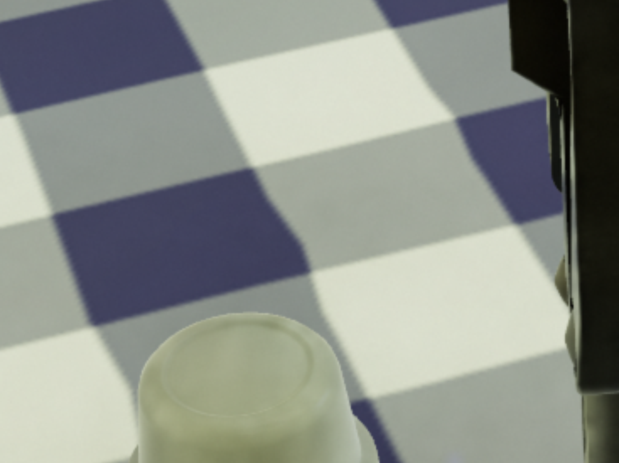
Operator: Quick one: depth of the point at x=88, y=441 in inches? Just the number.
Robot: 18.3
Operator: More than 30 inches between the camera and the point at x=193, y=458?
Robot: No.
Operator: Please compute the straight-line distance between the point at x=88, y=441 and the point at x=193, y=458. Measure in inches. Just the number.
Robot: 4.2
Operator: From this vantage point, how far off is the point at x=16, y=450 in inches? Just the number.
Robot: 18.3
